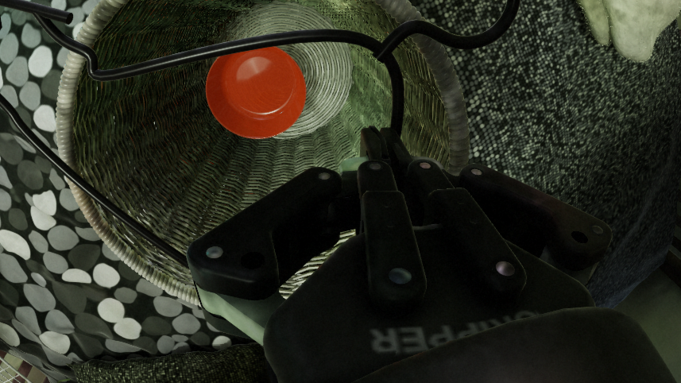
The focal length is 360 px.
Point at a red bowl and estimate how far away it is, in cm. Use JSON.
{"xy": [234, 83], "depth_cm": 44.5}
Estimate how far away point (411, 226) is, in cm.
8.6
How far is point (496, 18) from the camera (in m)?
0.461
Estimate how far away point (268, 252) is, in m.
0.085
